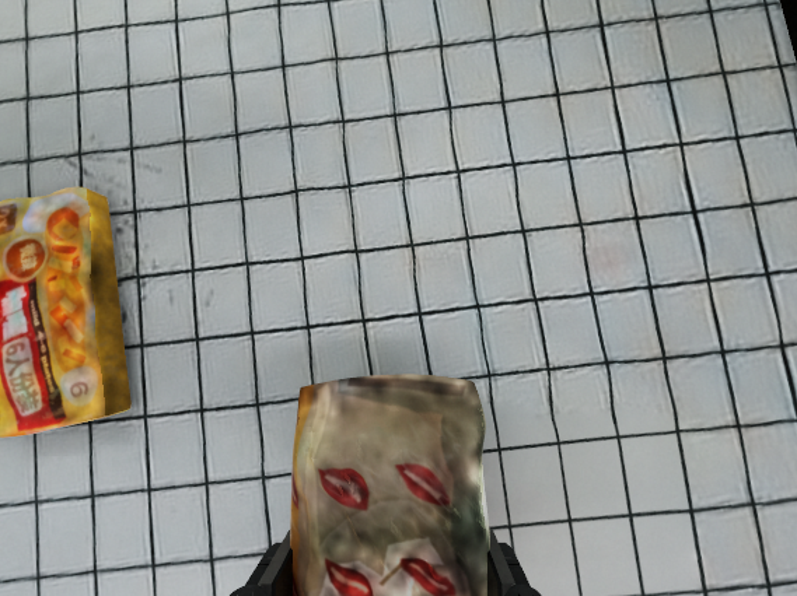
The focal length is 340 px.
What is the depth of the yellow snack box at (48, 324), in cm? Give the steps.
True size: about 15.3 cm
Edge pixels: (34, 197), (60, 428)
Apparent size = sqrt((60 - 34)^2 + (428 - 197)^2) = 232 px
Depth = focal length * true size / apparent size = 340 * 15.3 / 232 = 22.4 cm
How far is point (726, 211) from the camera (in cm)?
23.1
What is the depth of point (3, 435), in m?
0.211
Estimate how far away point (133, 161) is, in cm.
24.7
